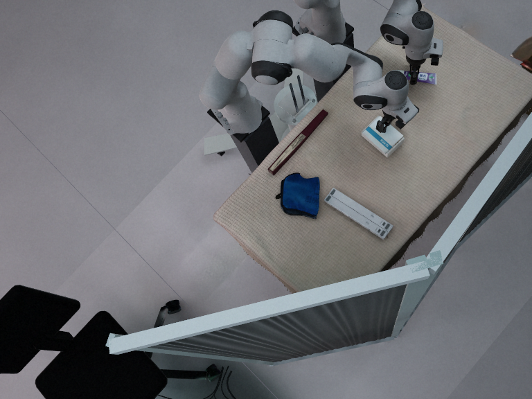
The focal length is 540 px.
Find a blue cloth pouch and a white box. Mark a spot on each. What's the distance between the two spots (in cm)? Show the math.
Blue cloth pouch: pixel (305, 194), depth ≈ 202.1 cm
White box: pixel (369, 134), depth ≈ 203.0 cm
Offset across the image ≈ 33.5 cm
Depth offset = 203.0 − 202.1 = 0.9 cm
Total distance = √(offset across the image² + depth offset²) = √(33.5² + 0.9²) = 33.5 cm
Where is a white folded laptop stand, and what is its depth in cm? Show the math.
Position in the image: (378, 224)
Edges: (328, 194), (388, 232)
Size in the image = √((388 − 328)² + (232 − 194)²) = 71 px
True size ≈ 26.1 cm
Distance from the camera = focal length × true size / size in the image = 540 × 26.1 / 71 = 198.5 cm
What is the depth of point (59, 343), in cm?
219.0
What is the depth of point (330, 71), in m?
1.588
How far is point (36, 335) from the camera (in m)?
2.073
